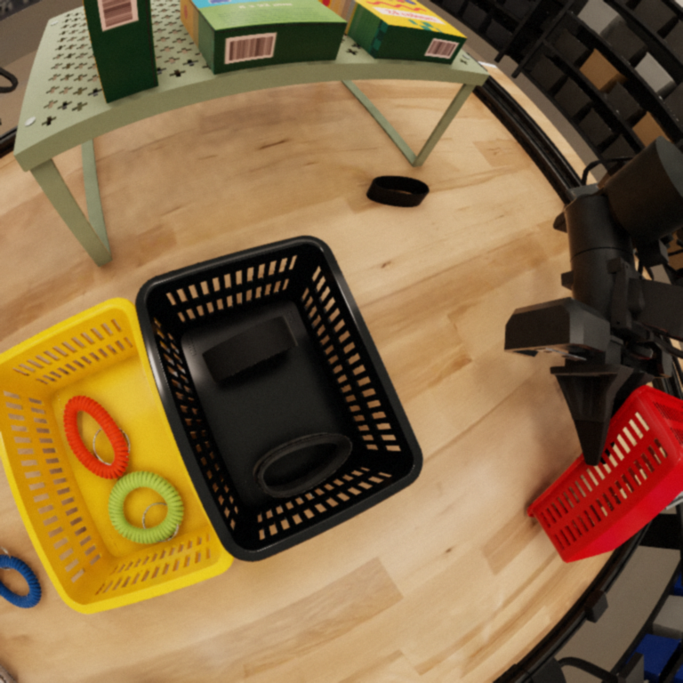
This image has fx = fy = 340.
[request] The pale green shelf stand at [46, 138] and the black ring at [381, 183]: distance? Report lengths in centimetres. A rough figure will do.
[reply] 26cm
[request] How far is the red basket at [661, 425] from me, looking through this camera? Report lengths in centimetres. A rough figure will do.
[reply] 15cm
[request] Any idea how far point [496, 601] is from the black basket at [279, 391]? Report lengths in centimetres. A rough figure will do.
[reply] 27cm
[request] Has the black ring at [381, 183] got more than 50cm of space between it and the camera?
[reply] Nope
